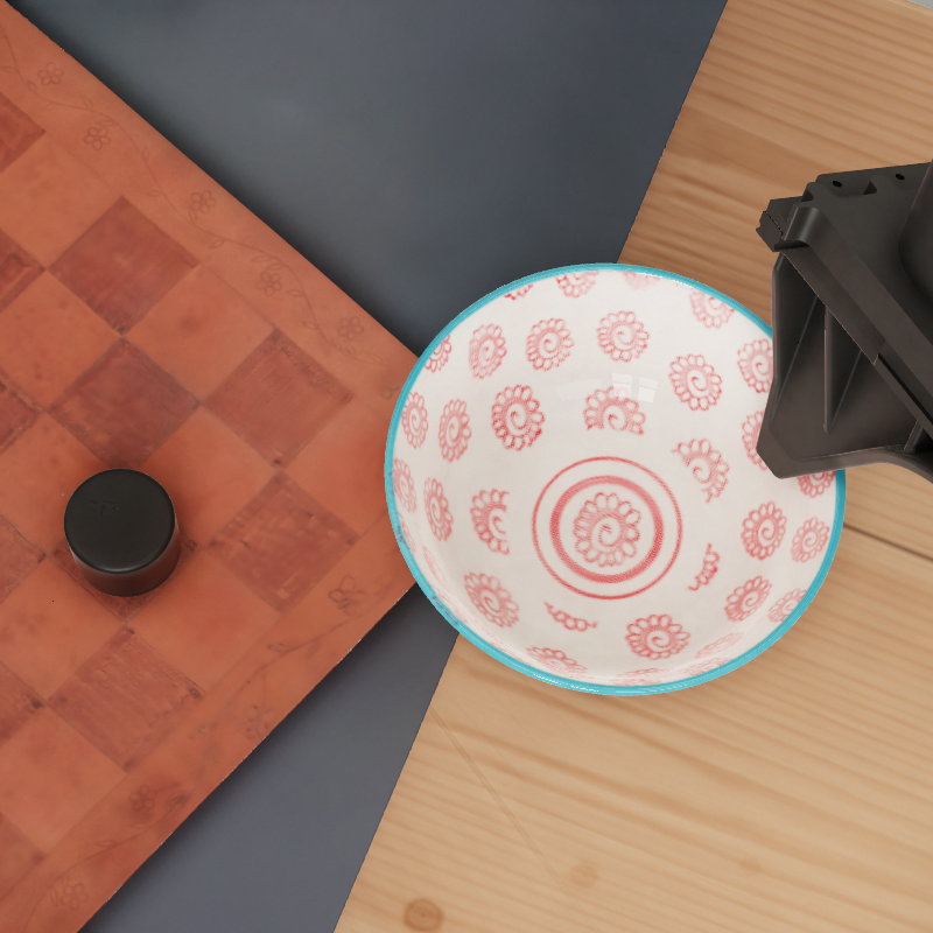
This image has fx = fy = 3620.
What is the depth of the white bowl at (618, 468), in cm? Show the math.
Actual size ~ 11.9 cm
Edges: (505, 284), (710, 680)
Size in the image = sqrt((710 - 505)**2 + (680 - 284)**2) = 446 px
Distance = focal length * actual size / size in the image = 3620 * 11.9 / 446 = 96.6 cm
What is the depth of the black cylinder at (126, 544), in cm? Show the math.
Actual size ~ 3.5 cm
Edges: (102, 471), (143, 593)
Size in the image = sqrt((143 - 102)**2 + (593 - 471)**2) = 129 px
Distance = focal length * actual size / size in the image = 3620 * 3.5 / 129 = 98.2 cm
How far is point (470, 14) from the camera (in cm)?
103.8
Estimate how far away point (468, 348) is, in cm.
94.8
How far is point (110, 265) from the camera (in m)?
1.000
